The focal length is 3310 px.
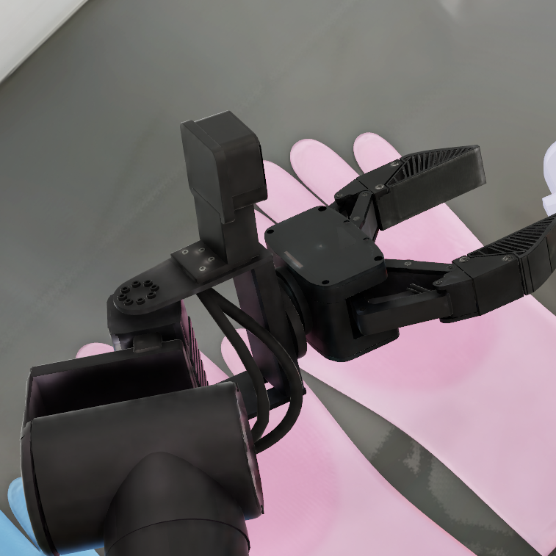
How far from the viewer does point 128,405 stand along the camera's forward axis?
1785mm

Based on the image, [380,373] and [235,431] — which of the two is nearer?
[235,431]

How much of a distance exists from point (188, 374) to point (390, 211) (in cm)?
19.7

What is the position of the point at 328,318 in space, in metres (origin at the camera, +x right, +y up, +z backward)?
(0.029, -0.023, -1.863)

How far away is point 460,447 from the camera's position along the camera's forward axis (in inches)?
81.86

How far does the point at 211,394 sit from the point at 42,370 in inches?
4.19

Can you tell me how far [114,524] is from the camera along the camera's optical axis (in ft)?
5.752

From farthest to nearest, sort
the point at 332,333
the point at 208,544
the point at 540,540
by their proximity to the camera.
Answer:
1. the point at 540,540
2. the point at 332,333
3. the point at 208,544

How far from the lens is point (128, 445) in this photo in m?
1.763

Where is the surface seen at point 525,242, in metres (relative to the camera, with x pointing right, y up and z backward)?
(0.140, 0.020, -1.874)

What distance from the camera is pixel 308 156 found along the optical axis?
2165 mm

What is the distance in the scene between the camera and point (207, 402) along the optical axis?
177.1 centimetres

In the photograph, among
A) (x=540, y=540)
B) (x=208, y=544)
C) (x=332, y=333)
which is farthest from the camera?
(x=540, y=540)

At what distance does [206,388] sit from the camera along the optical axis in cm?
178.5

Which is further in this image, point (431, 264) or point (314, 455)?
point (314, 455)

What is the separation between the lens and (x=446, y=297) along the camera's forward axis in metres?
1.855

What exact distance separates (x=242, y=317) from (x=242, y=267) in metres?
0.035

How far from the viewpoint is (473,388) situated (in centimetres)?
209.3

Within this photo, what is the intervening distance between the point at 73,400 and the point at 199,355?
0.089 metres

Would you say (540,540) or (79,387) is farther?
(540,540)

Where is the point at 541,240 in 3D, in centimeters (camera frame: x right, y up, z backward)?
(14.9, 2.1, -187.1)

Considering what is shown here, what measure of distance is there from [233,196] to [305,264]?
0.079m

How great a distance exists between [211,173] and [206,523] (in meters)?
0.200
